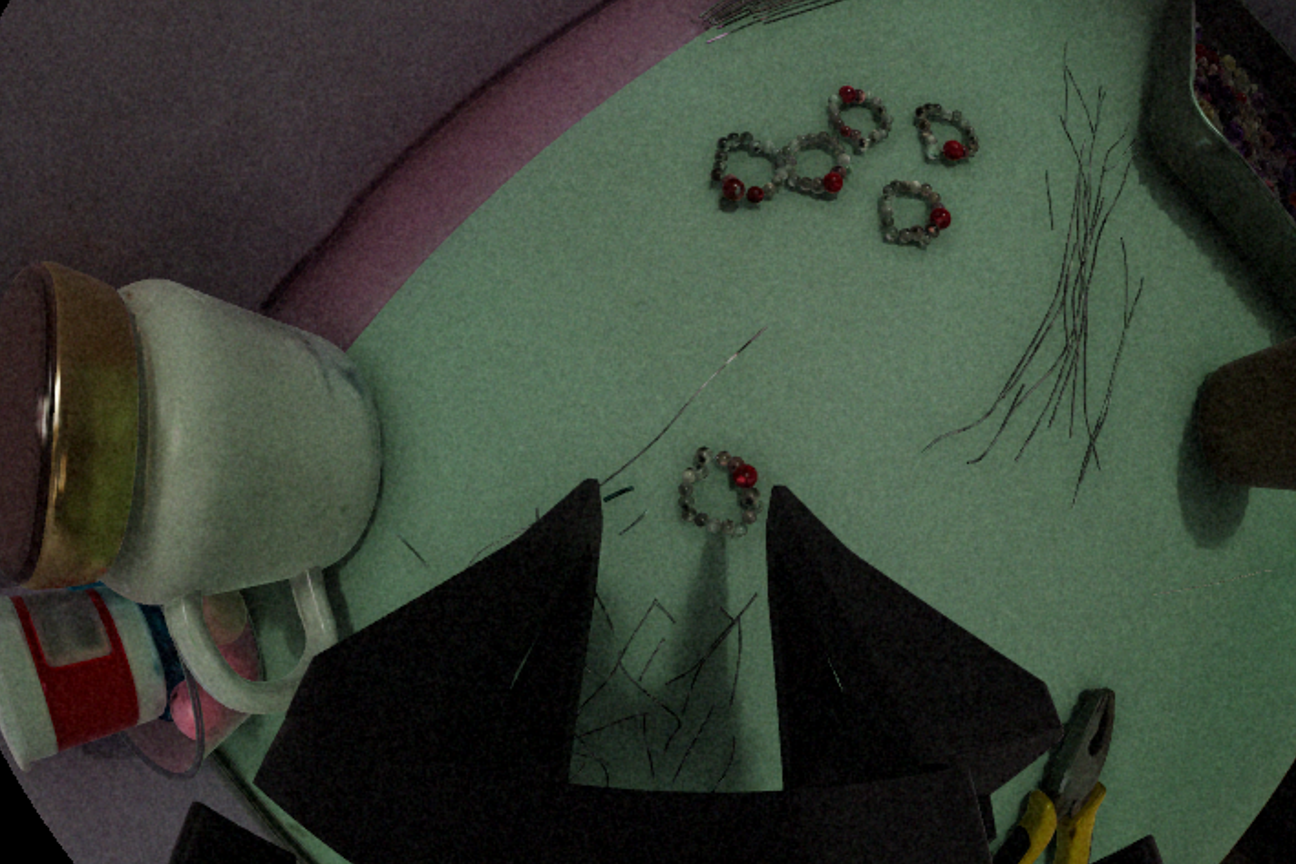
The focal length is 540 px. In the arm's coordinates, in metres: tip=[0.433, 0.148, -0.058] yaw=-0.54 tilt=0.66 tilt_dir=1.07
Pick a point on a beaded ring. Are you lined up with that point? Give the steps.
Beaded ring: at (737, 466)
Where the gripper would land if lowered vertically: (690, 492)
Gap right in the picture ≈ 0.015 m
Gap up in the picture ≈ 0.009 m
Picture right, in the arm's axes = (cos(yaw), sin(yaw)) = (cos(-0.54), sin(-0.54)) = (0.858, -0.514)
Picture up, in the arm's axes = (-sin(yaw), cos(yaw)) = (0.514, 0.858)
Move = gap right * picture right + gap up * picture up = 0.015 * (0.858, -0.514) + 0.009 * (0.514, 0.858) = (0.017, 0.000) m
Target = tip + move = (0.433, 0.148) + (0.017, 0.000) = (0.450, 0.148) m
Length of the move = sqrt(0.017^2 + 0.000^2) = 0.017 m
Lined up (within 0.02 m)? 0.017 < 0.02, so yes
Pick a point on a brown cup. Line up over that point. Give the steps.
Brown cup: at (1271, 408)
Where the gripper would land if lowered vertically: (690, 492)
Gap right in the picture ≈ 0.212 m
Gap up in the picture ≈ 0.023 m
Picture right, in the arm's axes = (cos(yaw), sin(yaw)) = (cos(-0.54), sin(-0.54)) = (0.858, -0.514)
Picture up, in the arm's axes = (-sin(yaw), cos(yaw)) = (0.514, 0.858)
Move = gap right * picture right + gap up * picture up = 0.212 * (0.858, -0.514) + 0.023 * (0.514, 0.858) = (0.194, -0.089) m
Target = tip + move = (0.433, 0.148) + (0.194, -0.089) = (0.627, 0.059) m
Length of the move = sqrt(0.194^2 + (-0.089)^2) = 0.213 m
Lined up before moving (within 0.02 m)? 0.213 >= 0.02, so no
